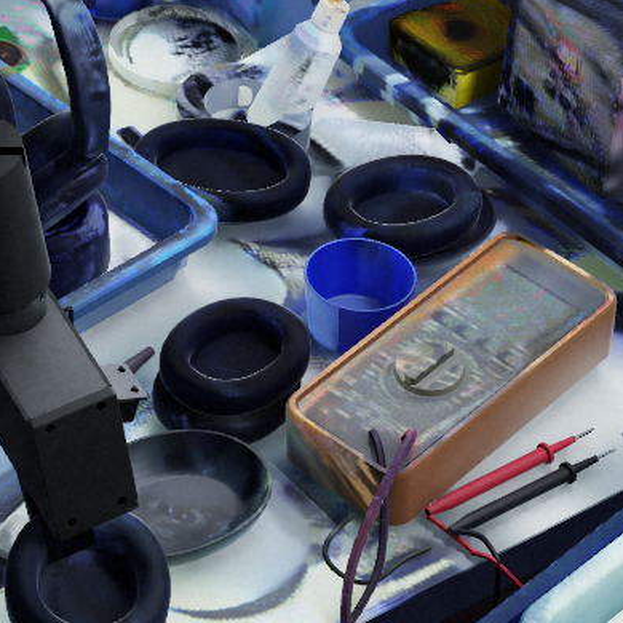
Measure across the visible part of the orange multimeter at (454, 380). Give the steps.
True span: about 9.7 cm
Endpoints: (397, 312), (506, 442)
Span in pixels = sqrt((506 - 397)^2 + (442 - 312)^2) = 170 px
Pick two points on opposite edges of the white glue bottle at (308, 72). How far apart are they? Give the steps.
True span: about 3.3 cm
Endpoints: (278, 55), (325, 82)
Span in pixels = sqrt((325 - 278)^2 + (82 - 55)^2) = 54 px
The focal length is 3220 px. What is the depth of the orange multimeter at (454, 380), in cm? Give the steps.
Distance from the camera = focal length * true span / span in pixels = 3220 * 9.7 / 170 = 183.7 cm
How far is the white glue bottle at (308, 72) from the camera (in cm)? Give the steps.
Distance from the camera = focal length * true span / span in pixels = 3220 * 3.3 / 54 = 196.8 cm
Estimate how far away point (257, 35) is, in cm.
208.2
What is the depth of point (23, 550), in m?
1.639
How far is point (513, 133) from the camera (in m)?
2.049
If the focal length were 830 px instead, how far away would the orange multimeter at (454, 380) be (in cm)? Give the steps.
Distance from the camera = focal length * true span / span in pixels = 830 * 9.7 / 170 = 47.4 cm
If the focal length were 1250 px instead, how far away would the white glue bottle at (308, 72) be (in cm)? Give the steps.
Distance from the camera = focal length * true span / span in pixels = 1250 * 3.3 / 54 = 76.4 cm
